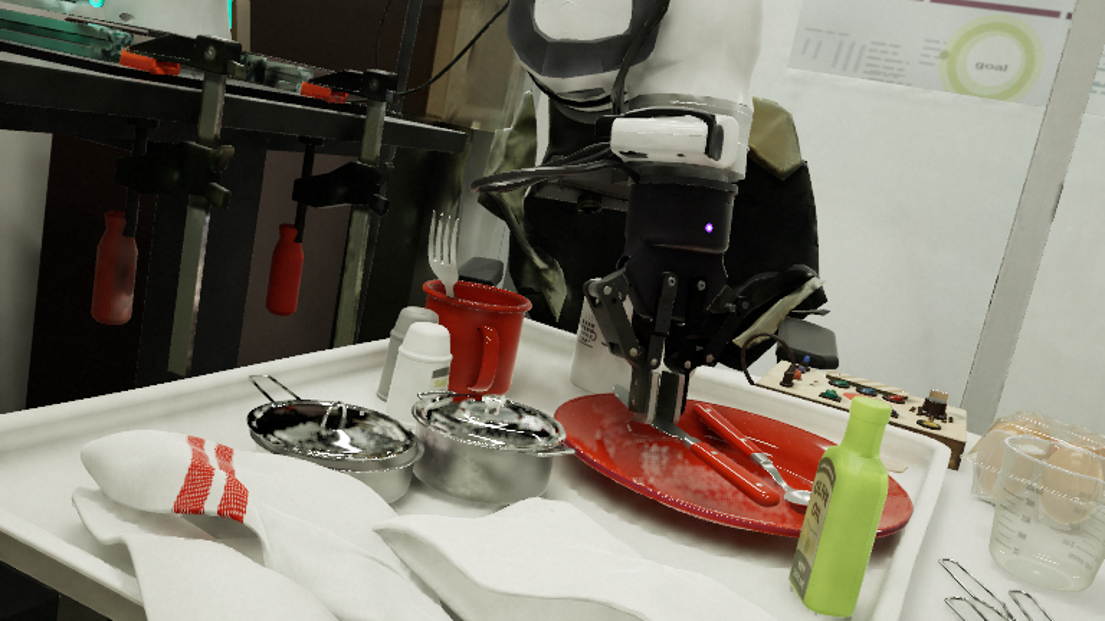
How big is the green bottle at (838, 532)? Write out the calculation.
Real span ~ 11.9 cm
Endpoints: (817, 612), (874, 398)
Apparent span = sqrt((874 - 817)**2 + (612 - 398)**2) = 221 px
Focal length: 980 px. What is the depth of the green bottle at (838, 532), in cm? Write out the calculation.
Depth = focal length * real span / apparent span = 980 * 11.9 / 221 = 52.8 cm
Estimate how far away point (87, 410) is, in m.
0.55
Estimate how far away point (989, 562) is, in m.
0.67
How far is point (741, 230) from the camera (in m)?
1.84
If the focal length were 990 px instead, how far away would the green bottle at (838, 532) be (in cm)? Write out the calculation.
Depth = focal length * real span / apparent span = 990 * 11.9 / 221 = 53.3 cm
